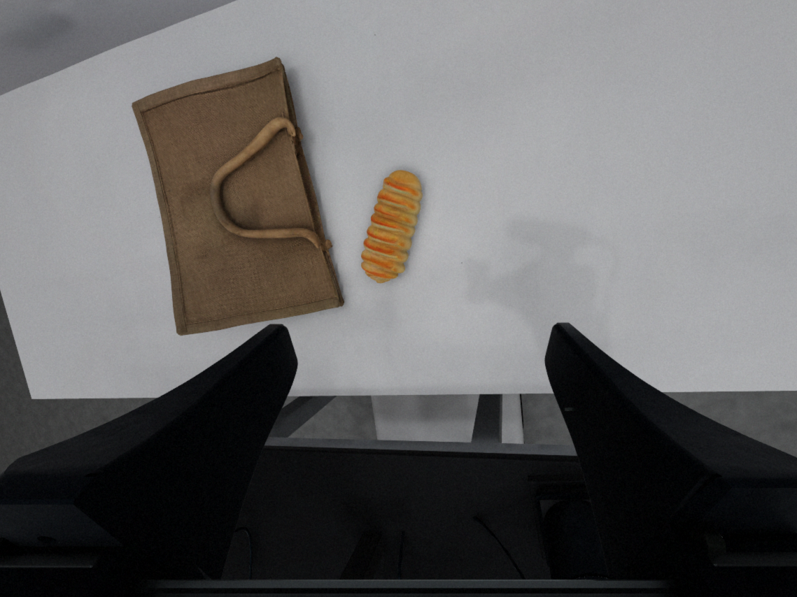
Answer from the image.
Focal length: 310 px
- Move the end effector until it points at the spot at pixel (343, 444) — how far in each direction, sideways and vertical?
- Left by 13.4 centimeters; down by 35.4 centimeters
- Distance and direction, both horizontal and vertical, from the gripper's aim to the spot at pixel (576, 556)?
- Right by 13.2 centimeters; down by 26.1 centimeters
- how much further does the gripper need to advance to be level with the long bread at (382, 268)
- 30.8 centimeters
- From the fingertips, how far forward (along the gripper axis) is the spot at pixel (576, 556)?
- 1.8 centimeters
